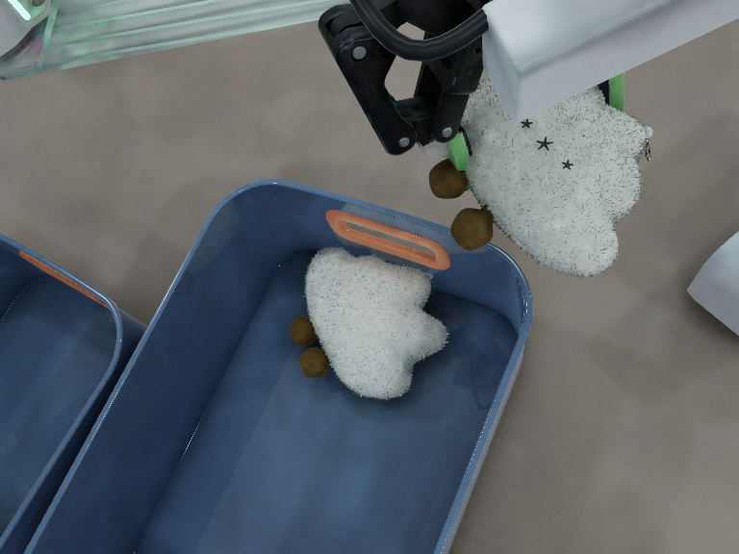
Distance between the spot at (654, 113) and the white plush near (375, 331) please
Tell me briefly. Around 9.9 in, point to point.
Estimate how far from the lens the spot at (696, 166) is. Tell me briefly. Approximately 15.6 in.
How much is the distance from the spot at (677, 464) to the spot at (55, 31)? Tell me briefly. Roughly 36.4 in in a straight line.
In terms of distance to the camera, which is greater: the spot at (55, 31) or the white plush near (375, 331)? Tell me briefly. The spot at (55, 31) is more distant.
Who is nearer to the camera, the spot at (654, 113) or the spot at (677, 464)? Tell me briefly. I'd say the spot at (677, 464).
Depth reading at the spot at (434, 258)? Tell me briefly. It's roughly 14.2 in from the lens.
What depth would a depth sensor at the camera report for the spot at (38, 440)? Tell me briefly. That's 17.3 in.
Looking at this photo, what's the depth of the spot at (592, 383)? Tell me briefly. Maybe 14.4 in.
